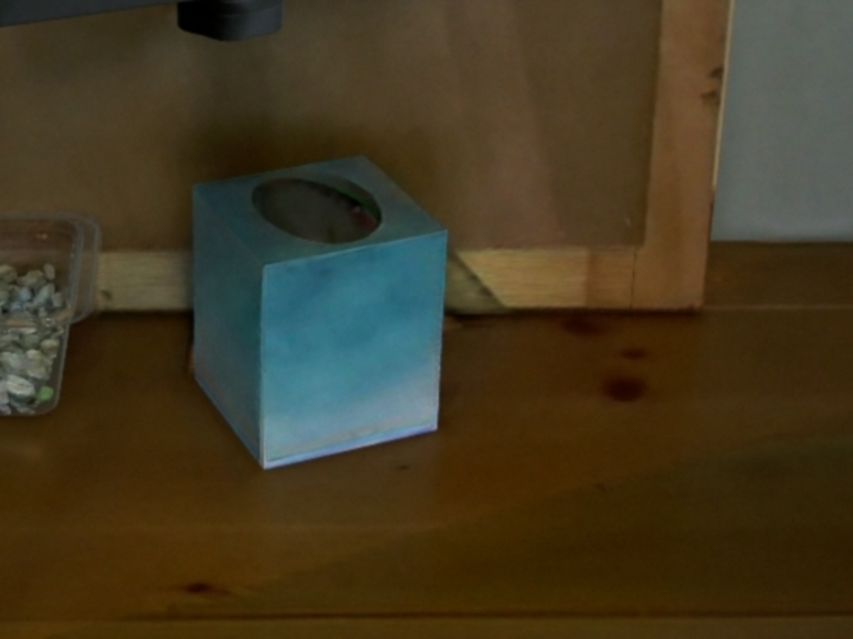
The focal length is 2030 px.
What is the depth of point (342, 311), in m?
1.121
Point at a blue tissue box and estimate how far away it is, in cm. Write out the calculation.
Pixel: (334, 292)
Edges: (319, 162), (322, 455)
Apparent size = sqrt((322 - 319)**2 + (455 - 162)**2) = 293 px
True size ~ 17.2 cm
Depth = focal length * true size / apparent size = 2030 * 17.2 / 293 = 119.2 cm
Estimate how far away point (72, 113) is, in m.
1.240
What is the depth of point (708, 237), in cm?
128.7
